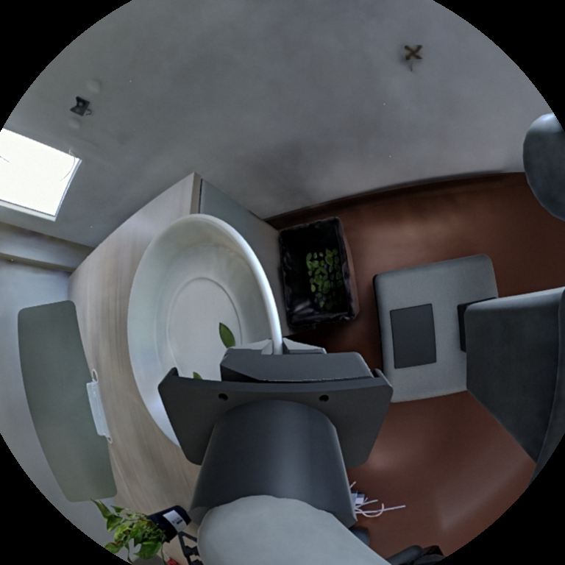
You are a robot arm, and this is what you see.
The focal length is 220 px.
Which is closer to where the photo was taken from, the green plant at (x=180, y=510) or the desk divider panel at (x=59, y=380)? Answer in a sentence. The green plant is closer.
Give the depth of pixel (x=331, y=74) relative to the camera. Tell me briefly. Roughly 319 mm from the viewpoint.
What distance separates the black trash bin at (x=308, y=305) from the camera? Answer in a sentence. I'd estimate 790 mm.
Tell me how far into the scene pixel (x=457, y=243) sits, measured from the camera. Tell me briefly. Roughly 730 mm.
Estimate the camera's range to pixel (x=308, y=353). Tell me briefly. Roughly 105 mm from the viewpoint.
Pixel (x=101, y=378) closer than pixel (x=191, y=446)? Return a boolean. false
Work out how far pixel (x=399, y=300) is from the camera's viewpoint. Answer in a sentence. Pixel (x=399, y=300) sits about 656 mm away.
